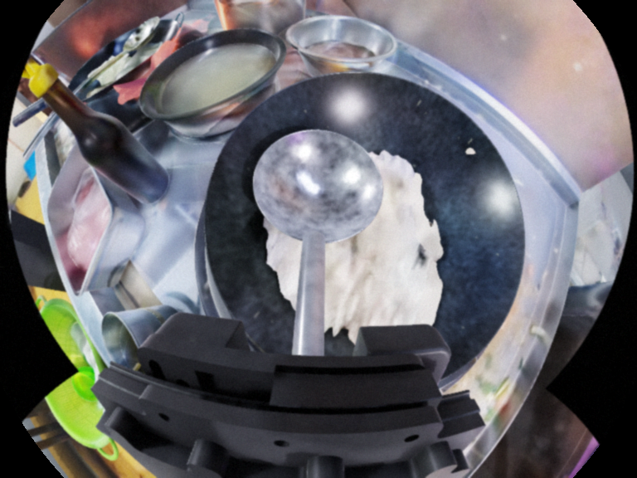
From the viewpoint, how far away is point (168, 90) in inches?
13.19

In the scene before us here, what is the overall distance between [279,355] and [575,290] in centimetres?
77.5

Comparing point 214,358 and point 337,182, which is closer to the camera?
point 214,358

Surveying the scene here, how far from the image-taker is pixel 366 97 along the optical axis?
0.278 metres

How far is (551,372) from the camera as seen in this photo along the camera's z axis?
1.073 feet

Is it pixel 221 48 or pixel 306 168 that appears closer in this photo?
pixel 306 168

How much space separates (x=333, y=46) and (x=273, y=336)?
56.0cm

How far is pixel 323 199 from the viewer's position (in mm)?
257

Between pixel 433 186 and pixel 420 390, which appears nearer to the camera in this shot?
pixel 420 390

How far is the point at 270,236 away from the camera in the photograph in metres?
0.259

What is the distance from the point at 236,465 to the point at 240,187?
0.250 metres

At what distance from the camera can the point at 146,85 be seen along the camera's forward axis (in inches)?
11.99

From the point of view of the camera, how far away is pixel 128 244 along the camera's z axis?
11.28 inches

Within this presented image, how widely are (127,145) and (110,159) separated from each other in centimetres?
3.0

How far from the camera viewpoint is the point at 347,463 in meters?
0.029

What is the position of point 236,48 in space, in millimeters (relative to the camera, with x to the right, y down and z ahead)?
(-169, -393, 367)

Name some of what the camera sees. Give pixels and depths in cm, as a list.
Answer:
- steel rectangular tray (118, 233): 25.4 cm
- long silver metal ladle (324, 171): 26.1 cm
- dark sauce bottle (114, 158): 21.6 cm

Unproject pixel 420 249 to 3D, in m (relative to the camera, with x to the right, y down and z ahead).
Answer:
(0.129, 0.013, 0.288)
